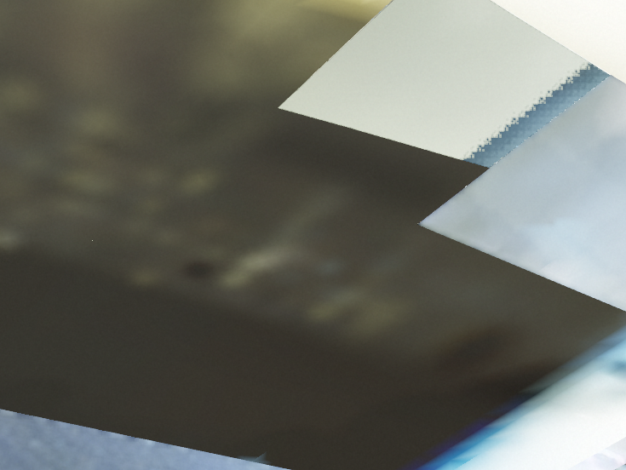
Q: the depth at pixel (48,449) (meters)?
A: About 4.08 m from the camera.
Q: Give me the depth of pixel (443,4). In meters, please.
A: Maybe 2.87 m.
Q: Which would the camera see as farther away: pixel (77,467) or pixel (449,89)?
A: I'd go with pixel (77,467).
Q: How far from the camera would you say pixel (83,432) is (meters)?
A: It's roughly 4.22 m from the lens.
Q: Along the viewing direction, how far away is pixel (387,6) (meters)?
A: Approximately 2.84 m.
Q: Now find how far pixel (83,432) is from pixel (48,449). In meters, please.
A: I get 0.18 m.
Q: Could you tell me how far apart pixel (339,53) and pixel (443,4) really are (meters)?
A: Approximately 0.28 m.
